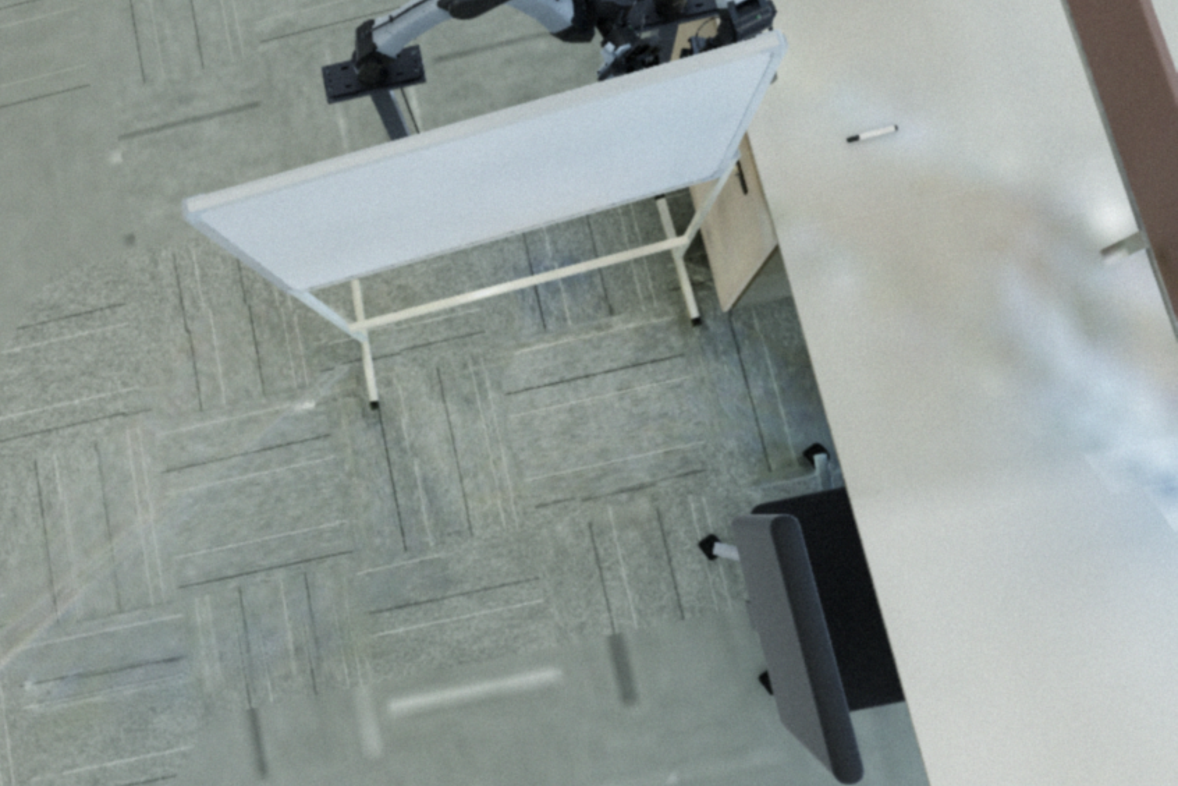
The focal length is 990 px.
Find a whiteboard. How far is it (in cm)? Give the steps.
Pixel: (529, 176)
Edges: (229, 252), (761, 100)
Apparent span = sqrt((761 - 229)**2 + (252 - 100)**2) = 553 px
True span ~ 90.5 cm
Distance from the camera = focal length * true span / apparent span = 990 * 90.5 / 553 = 162.0 cm
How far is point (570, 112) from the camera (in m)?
1.433
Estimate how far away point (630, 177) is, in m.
1.826
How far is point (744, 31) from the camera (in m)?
1.653
